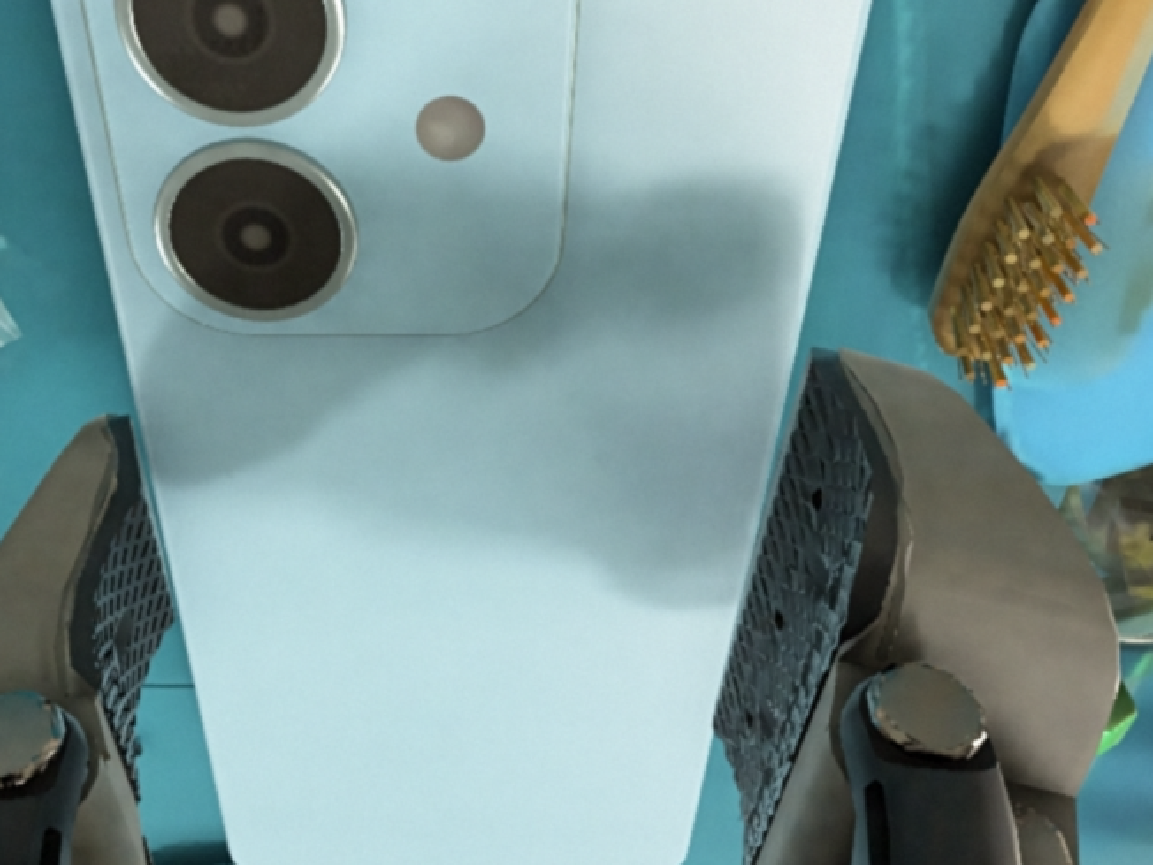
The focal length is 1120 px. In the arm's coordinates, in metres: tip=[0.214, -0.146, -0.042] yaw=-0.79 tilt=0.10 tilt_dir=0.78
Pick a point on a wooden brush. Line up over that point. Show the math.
Wooden brush: at (1037, 200)
Spot straight below the gripper: (459, 319)
Gap right in the image ~ 0.067 m
Gap up in the image ~ 0.024 m
Image right, in the arm's axes = (cos(yaw), sin(yaw)) = (cos(-0.79), sin(-0.79)) = (0.704, -0.710)
Image up, in the arm's axes = (-sin(yaw), cos(yaw)) = (0.710, 0.704)
Move = gap right * image right + gap up * image up = 0.067 * (0.704, -0.710) + 0.024 * (0.710, 0.704) = (0.064, -0.031) m
New position = tip + move = (0.214, -0.146) + (0.064, -0.031) = (0.278, -0.177) m
Distance to move = sqrt(0.064**2 + (-0.031)**2) = 0.071 m
Lined up before moving (within 0.02 m)? 0.071 >= 0.02, so no
